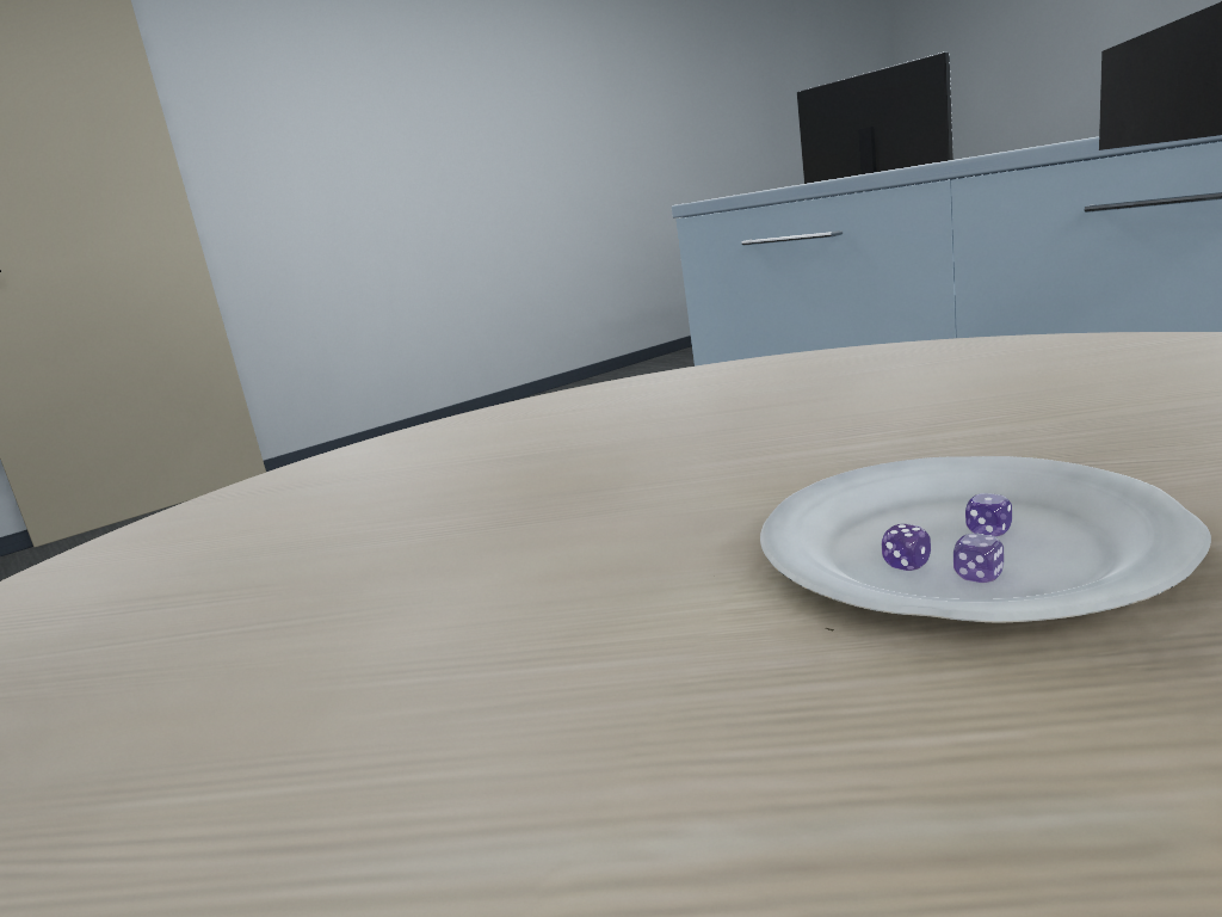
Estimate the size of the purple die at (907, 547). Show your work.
Physical size: about 1.8 cm
Endpoints: (882, 547), (930, 547)
Apparent size = 930 - 882 = 48 px
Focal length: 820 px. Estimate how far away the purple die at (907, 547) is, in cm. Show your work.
Depth = focal length * physical size / apparent size = 820 * 1.8 / 48 = 30.8 cm
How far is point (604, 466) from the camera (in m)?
0.518
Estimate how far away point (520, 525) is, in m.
0.437
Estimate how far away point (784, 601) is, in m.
0.313
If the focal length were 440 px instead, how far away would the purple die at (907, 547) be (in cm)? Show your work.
Depth = focal length * physical size / apparent size = 440 * 1.8 / 48 = 16.5 cm
